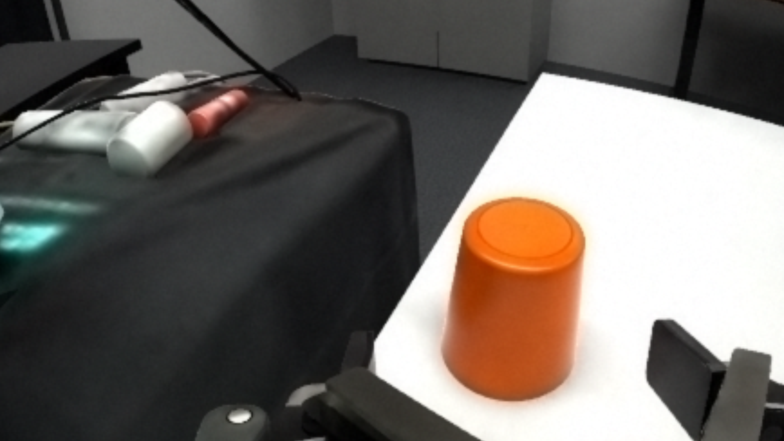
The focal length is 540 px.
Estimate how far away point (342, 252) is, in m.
0.367
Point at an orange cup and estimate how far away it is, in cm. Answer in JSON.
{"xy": [537, 306], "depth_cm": 23.7}
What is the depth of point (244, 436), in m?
0.098
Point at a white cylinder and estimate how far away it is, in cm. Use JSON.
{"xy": [145, 158], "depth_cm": 34.1}
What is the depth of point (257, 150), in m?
0.371
